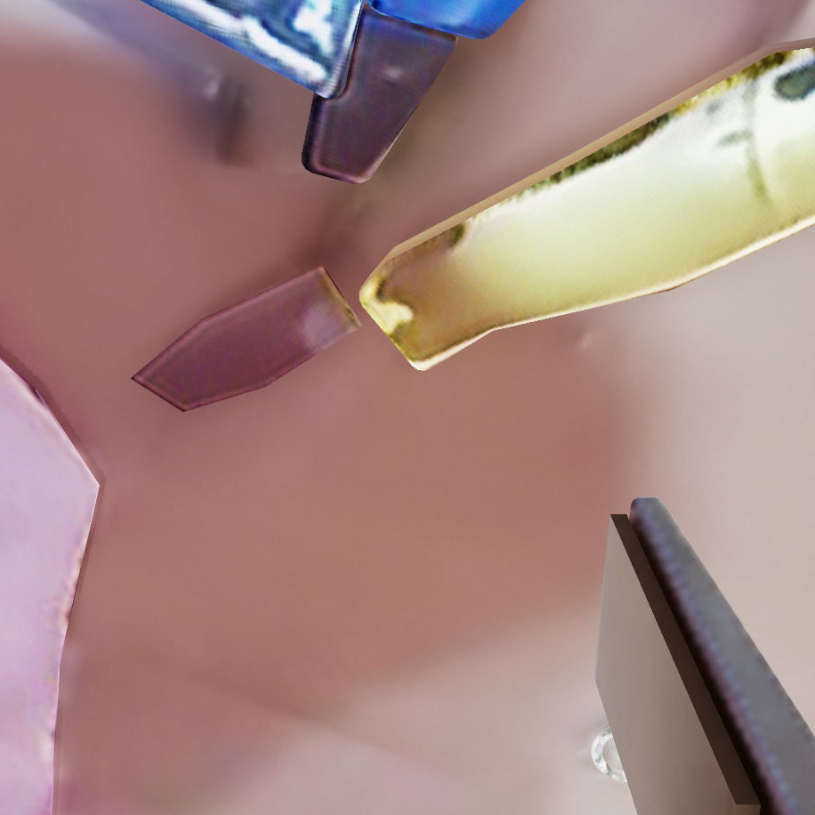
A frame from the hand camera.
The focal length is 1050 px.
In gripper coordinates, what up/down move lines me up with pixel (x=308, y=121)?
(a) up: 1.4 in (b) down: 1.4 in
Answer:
a
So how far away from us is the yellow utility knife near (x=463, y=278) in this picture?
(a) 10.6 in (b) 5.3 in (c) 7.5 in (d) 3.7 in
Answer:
a
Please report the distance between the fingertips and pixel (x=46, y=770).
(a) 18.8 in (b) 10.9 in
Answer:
b
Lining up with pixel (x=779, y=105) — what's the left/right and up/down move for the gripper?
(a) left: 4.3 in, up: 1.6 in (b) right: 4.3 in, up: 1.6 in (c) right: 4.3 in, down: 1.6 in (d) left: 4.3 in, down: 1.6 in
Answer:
b
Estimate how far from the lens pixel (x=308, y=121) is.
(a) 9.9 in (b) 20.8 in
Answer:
a
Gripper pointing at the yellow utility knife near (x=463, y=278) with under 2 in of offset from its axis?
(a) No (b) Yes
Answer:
b
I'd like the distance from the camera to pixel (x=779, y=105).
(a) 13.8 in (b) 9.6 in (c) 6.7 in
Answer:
b
